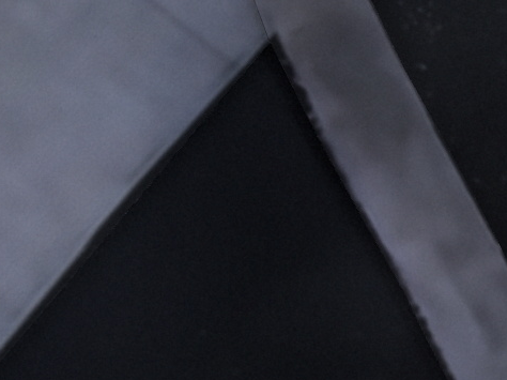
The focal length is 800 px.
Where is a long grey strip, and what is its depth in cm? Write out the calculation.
Location: (479, 345)
Edges: (362, 219), (459, 168)
Span in pixels = √((459 - 362)² + (219 - 168)²) = 110 px
Physical span ≈ 3.6 cm
Distance = focal length · physical span / span in pixels = 800 · 3.6 / 110 = 26.2 cm
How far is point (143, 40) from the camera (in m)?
0.268
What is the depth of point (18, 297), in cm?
24.8
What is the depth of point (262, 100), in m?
0.265
